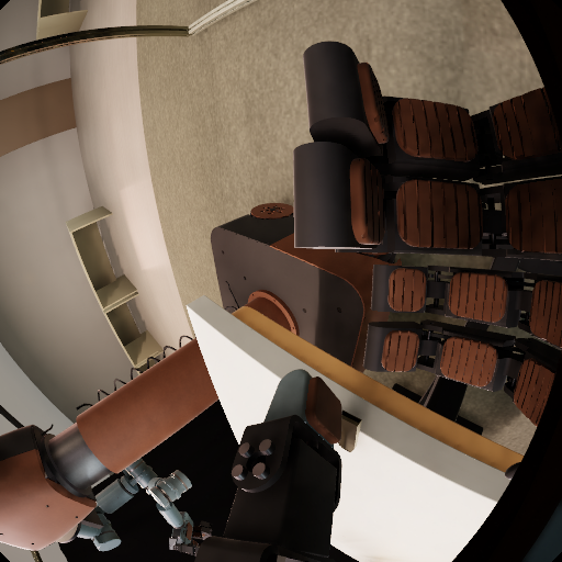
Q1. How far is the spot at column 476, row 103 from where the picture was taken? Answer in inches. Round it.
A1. Approximately 15 in.

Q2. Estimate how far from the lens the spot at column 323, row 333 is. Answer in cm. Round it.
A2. Approximately 64 cm.

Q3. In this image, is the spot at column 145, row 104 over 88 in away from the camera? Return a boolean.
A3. False

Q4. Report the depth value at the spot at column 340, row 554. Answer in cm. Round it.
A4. Approximately 92 cm.

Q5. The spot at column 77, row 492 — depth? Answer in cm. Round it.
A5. Approximately 31 cm.

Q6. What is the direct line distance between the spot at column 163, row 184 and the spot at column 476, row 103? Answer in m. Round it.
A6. Approximately 1.65 m.

